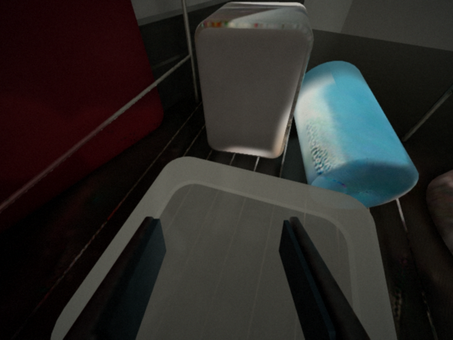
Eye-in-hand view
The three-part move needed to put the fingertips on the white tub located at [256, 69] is 26 millimeters right, 75 millimeters up and 104 millimeters forward.
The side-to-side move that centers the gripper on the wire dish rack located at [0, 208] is 136 millimeters left.
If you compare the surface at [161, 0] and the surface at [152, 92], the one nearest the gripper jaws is the surface at [152, 92].
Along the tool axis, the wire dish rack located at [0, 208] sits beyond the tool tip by 24 millimeters.
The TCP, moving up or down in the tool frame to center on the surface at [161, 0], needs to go 166 millimeters up.
